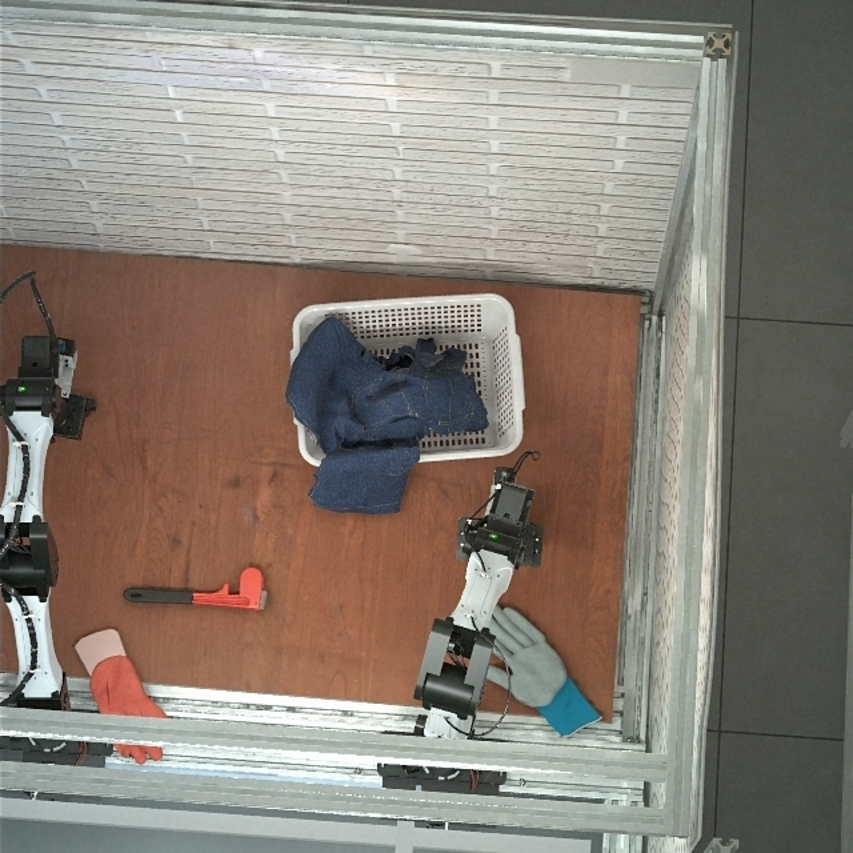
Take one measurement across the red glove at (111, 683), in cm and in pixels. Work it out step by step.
Actual size: about 7.7 cm
Endpoints: (92, 695), (135, 670)
Size in the image = sqrt((135 - 92)^2 + (695 - 670)^2) = 50 px
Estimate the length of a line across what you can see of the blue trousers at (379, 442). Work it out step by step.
Actual size: about 26.8 cm
Endpoints: (364, 513), (400, 348)
Size in the image = sqrt((400 - 364)^2 + (513 - 348)^2) = 169 px
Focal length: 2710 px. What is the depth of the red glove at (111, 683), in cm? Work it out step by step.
Depth = focal length * actual size / size in the image = 2710 * 7.7 / 50 = 417.3 cm
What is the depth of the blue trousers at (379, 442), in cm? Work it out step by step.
Depth = focal length * actual size / size in the image = 2710 * 26.8 / 169 = 429.8 cm
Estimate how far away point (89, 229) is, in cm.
436.1
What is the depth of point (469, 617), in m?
3.839
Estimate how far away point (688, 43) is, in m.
3.440
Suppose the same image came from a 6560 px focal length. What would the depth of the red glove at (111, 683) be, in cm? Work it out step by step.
Depth = focal length * actual size / size in the image = 6560 * 7.7 / 50 = 1010.2 cm
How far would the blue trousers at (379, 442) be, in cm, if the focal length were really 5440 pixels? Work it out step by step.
Depth = focal length * actual size / size in the image = 5440 * 26.8 / 169 = 862.7 cm
